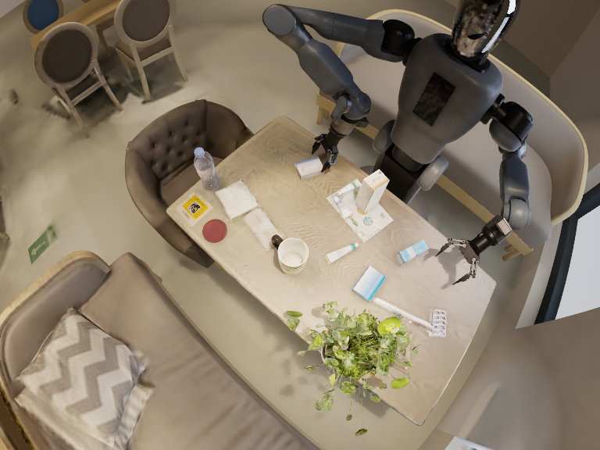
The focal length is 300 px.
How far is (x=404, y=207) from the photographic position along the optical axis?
1.123m

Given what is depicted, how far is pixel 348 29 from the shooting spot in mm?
727

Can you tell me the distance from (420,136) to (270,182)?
1.852ft

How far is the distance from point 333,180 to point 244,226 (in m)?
0.378

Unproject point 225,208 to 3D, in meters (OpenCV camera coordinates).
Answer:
(-0.266, -0.060, 1.063)

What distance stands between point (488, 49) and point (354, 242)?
2.442 ft

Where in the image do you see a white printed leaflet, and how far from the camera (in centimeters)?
(376,216), 109.7 centimeters

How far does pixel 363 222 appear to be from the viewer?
1.084m

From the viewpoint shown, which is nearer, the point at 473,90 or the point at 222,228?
the point at 473,90

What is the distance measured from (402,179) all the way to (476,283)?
494 millimetres

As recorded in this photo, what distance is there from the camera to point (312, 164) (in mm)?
1142

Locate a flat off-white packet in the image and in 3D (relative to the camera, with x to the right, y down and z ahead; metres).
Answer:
(264, 224), at (-0.123, -0.001, 1.050)

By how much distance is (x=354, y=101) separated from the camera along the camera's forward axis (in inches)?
33.63

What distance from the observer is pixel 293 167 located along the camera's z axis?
1162 millimetres

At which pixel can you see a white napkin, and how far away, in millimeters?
(244, 201), 1085 millimeters

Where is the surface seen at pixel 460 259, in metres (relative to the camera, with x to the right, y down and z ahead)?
(0.614, 0.133, 1.049)

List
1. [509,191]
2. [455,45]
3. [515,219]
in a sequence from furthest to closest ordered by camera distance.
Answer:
1. [509,191]
2. [515,219]
3. [455,45]

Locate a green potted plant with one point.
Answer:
[357, 344]

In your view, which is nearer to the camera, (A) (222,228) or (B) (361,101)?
(B) (361,101)

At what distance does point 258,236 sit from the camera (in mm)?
1034

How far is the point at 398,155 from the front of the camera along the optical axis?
3.362 ft

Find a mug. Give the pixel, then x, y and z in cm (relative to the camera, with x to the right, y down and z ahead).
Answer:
[287,249], at (-4.1, 7.9, 97.7)
